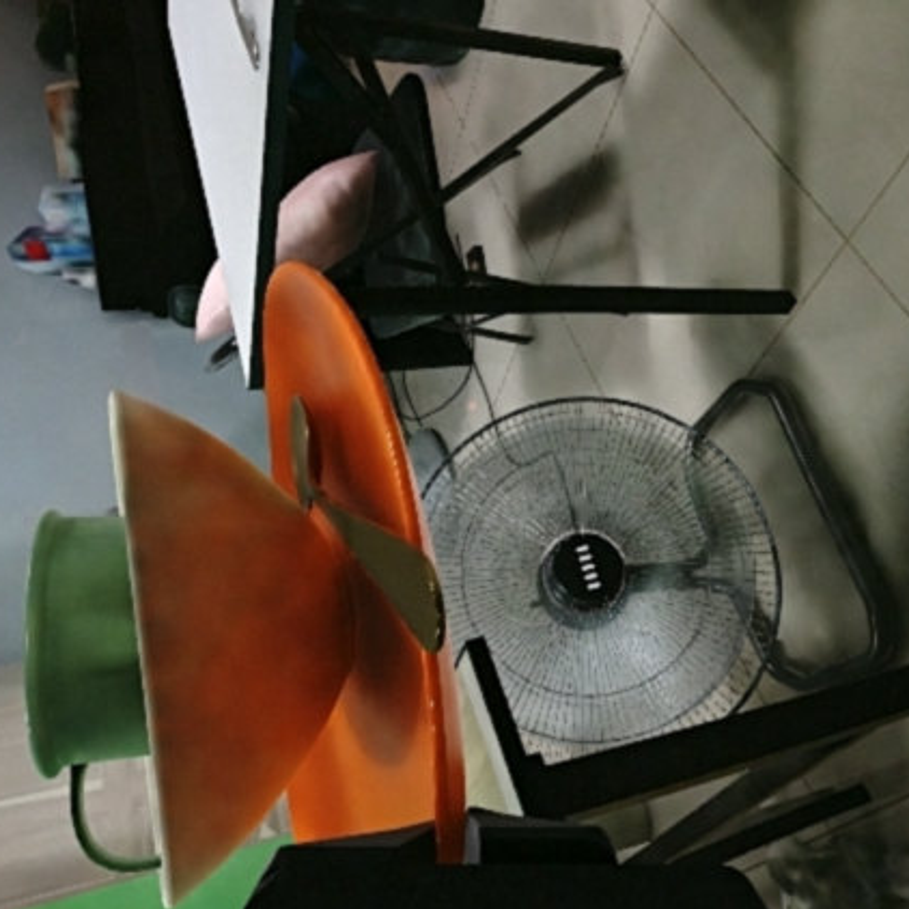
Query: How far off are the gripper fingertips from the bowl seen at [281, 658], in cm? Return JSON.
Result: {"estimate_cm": 8.0}
